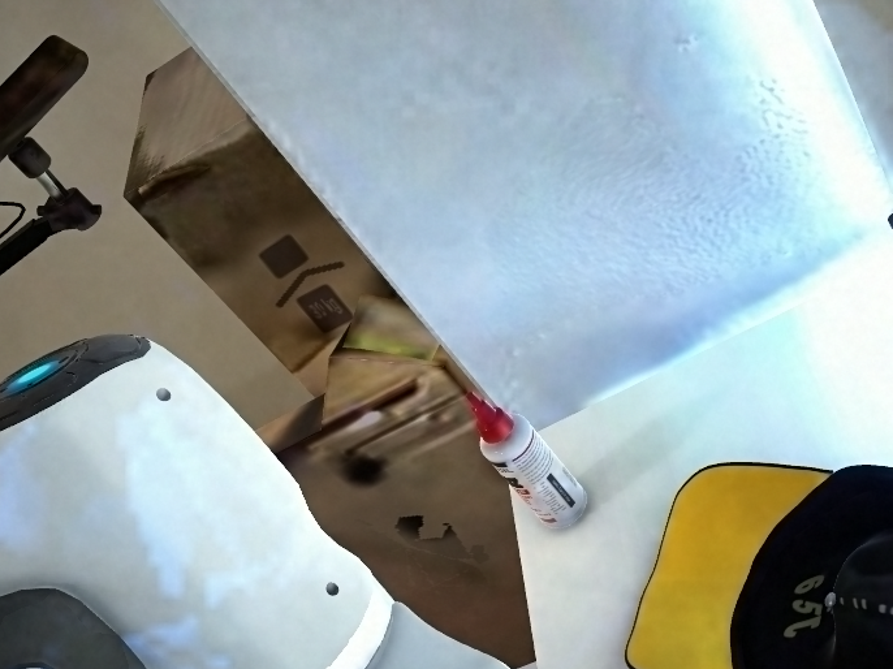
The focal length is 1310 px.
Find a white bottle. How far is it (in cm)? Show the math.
Location: (534, 462)
Opposite edges: (514, 490), (555, 456)
Apparent size = √((555 - 514)² + (490 - 456)²) = 53 px
True size ≈ 4.0 cm
Depth = focal length · true size / apparent size = 1310 · 4.0 / 53 = 98.9 cm
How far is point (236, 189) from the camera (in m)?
1.36
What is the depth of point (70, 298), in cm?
211.6
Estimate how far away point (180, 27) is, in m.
0.86
